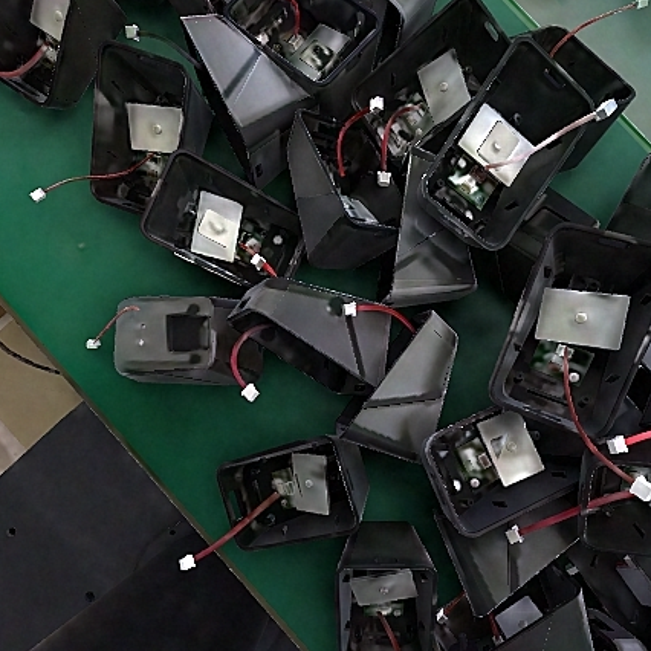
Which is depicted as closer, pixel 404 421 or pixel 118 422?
pixel 404 421

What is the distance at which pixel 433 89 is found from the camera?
214 mm

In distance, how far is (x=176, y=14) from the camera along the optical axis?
0.253 m

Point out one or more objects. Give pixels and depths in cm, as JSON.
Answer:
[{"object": "housing", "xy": [379, 572], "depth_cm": 18.0}]

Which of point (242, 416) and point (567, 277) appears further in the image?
point (242, 416)

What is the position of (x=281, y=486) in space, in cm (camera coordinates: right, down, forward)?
(-2.0, 7.8, 20.3)

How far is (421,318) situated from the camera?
197 mm

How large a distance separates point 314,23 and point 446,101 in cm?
7.7

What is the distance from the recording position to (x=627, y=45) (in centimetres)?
23.6

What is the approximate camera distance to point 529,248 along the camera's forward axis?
0.181 m

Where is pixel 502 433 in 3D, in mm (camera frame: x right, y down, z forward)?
(74, 46, 173)

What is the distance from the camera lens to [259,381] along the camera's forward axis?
218mm

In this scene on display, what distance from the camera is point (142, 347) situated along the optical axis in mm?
202

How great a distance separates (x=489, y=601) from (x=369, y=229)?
15.4 centimetres

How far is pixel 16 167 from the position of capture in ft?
0.815

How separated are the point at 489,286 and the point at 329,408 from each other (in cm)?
10.0

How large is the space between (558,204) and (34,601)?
2.316ft

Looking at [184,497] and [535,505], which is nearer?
[535,505]
